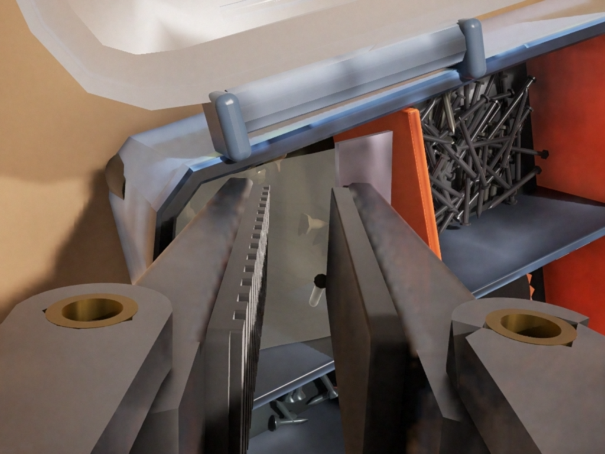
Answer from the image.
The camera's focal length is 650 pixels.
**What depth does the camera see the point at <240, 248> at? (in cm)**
7.7 centimeters

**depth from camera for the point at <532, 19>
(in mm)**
164 millimeters

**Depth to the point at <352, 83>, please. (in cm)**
11.0 centimeters

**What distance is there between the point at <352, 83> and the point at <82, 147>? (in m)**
0.072 meters

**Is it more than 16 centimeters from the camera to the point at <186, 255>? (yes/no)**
No

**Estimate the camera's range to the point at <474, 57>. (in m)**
0.119 meters

